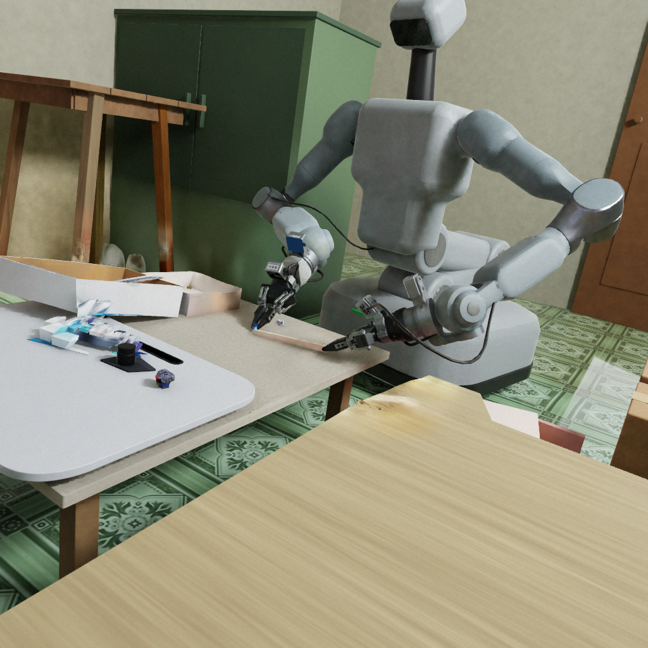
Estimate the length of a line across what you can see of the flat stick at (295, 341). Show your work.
Real size ≈ 16.6 cm
Endpoints: (251, 331), (321, 348)
Apparent size = √((321 − 251)² + (348 − 331)²) = 72 px
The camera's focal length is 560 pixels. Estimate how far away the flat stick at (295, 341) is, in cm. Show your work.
Distance from the camera = focal length × real size ÷ apparent size = 560 × 16.6 ÷ 72 = 129.1 cm
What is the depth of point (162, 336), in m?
1.16
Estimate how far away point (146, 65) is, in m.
2.27
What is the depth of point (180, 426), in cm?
76.3
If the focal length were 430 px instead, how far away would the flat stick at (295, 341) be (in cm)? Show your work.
Distance from the camera = focal length × real size ÷ apparent size = 430 × 16.6 ÷ 72 = 99.1 cm
